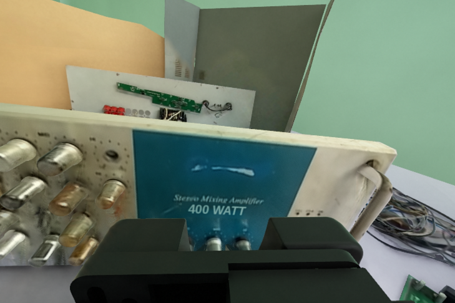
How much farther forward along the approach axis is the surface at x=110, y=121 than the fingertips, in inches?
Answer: 0.4 in
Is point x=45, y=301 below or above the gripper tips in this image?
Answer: Below
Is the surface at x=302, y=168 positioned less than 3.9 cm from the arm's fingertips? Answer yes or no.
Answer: No
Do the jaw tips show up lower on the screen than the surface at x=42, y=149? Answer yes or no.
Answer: Yes
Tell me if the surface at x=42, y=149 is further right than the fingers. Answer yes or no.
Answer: No
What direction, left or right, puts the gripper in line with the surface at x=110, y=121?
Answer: Left
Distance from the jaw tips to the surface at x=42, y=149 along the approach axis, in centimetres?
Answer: 0.5 cm
